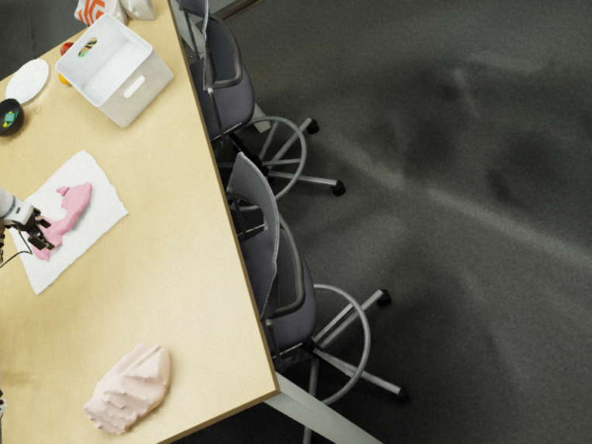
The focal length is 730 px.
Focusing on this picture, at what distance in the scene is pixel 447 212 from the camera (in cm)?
310.6

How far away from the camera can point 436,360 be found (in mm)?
2832

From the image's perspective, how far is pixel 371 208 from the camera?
326.6cm

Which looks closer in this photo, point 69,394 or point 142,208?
point 69,394

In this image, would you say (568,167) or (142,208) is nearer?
(142,208)

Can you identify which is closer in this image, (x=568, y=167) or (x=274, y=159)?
(x=568, y=167)

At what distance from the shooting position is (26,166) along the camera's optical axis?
9.138 feet

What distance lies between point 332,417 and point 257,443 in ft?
2.513

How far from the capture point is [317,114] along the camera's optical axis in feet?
11.956

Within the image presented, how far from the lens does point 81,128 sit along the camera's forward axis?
2.753 m

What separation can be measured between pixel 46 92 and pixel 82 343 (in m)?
1.183

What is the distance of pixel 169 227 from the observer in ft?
7.684

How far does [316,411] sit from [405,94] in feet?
5.915

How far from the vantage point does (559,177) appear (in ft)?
9.771

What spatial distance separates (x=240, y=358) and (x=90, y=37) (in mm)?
1459

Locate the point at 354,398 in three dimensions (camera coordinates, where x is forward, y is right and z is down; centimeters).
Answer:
(289.3, 22.8, 69.2)

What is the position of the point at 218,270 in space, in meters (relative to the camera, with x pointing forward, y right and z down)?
(2.182, -0.231, 0.146)

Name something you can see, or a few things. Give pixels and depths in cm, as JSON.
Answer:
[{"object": "white plate", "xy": [21, 84], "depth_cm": 304.6}, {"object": "light pink cloth", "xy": [114, 401], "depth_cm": 201.7}, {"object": "chair", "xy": [226, 85], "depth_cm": 264.4}, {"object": "white storage box", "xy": [105, 77], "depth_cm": 282.8}]
